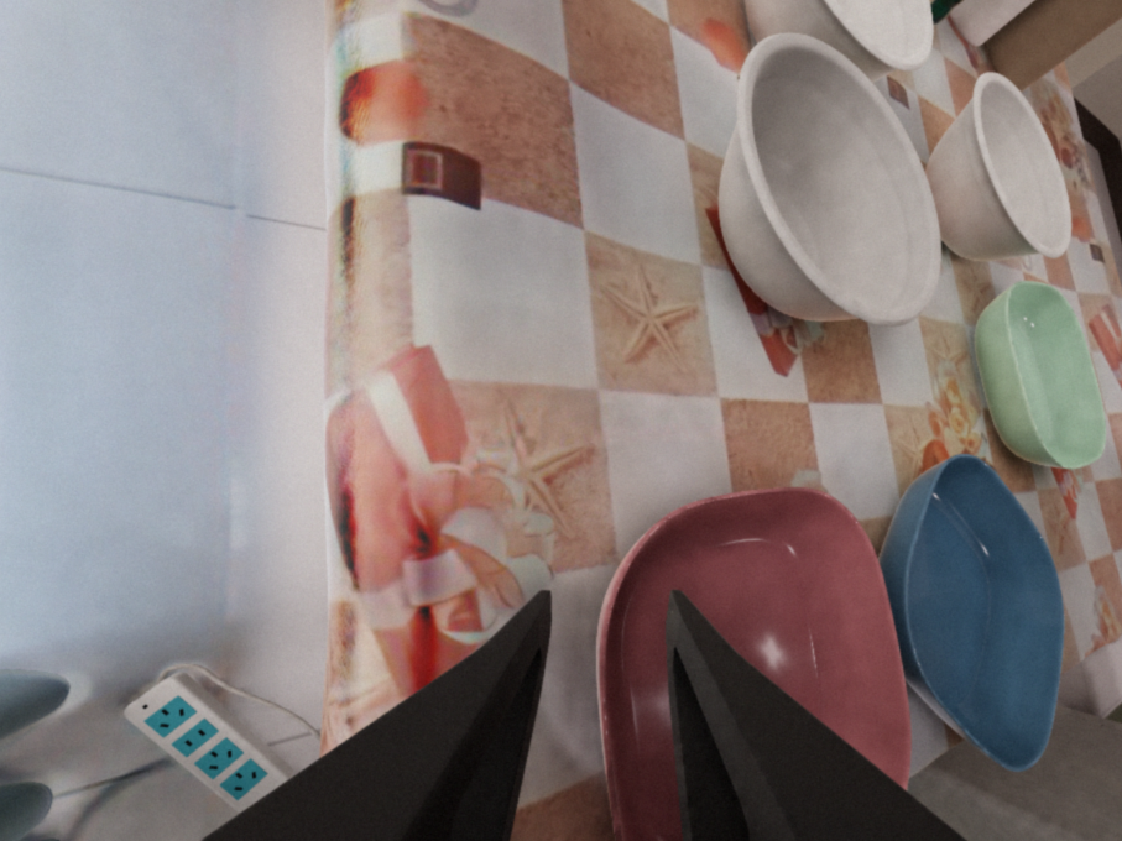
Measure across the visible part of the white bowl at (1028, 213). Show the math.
Physical size ≈ 11.2 cm
Edges: (973, 88), (1014, 258)
Size in the image = √((1014 - 973)² + (258 - 88)²) = 175 px
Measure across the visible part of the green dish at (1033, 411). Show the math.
Physical size ≈ 14.4 cm
Edges: (1012, 284), (1063, 468)
Size in the image = √((1063 - 1012)² + (468 - 284)²) = 191 px
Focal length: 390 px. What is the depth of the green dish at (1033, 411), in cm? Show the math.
Depth = focal length · physical size / size in the image = 390 · 14.4 / 191 = 29.4 cm
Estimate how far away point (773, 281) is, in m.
0.172
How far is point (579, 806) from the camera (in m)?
0.125
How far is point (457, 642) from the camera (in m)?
0.116
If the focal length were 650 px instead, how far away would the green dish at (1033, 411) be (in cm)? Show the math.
Depth = focal length · physical size / size in the image = 650 · 14.4 / 191 = 49.0 cm
